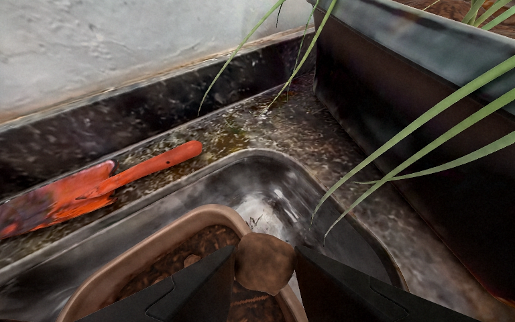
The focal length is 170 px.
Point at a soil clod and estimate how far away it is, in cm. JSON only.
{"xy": [261, 265], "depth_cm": 6.4}
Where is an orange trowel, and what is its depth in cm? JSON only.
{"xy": [95, 182], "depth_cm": 25.1}
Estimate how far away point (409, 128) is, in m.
0.116
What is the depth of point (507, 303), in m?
0.152
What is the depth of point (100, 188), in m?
0.238
